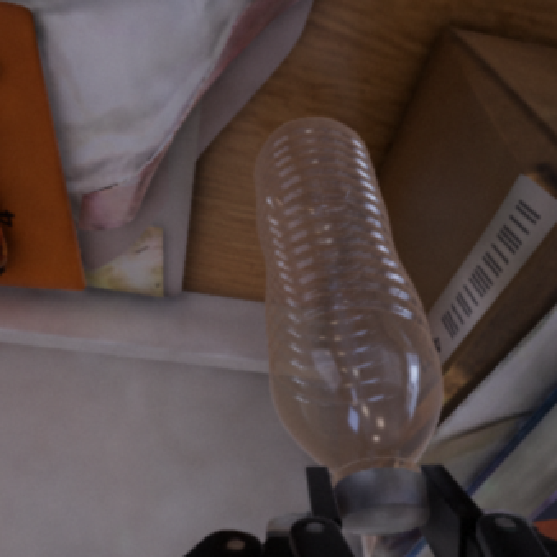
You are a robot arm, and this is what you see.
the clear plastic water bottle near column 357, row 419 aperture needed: 2.2 in.
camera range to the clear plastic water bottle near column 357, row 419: 6.1 in.
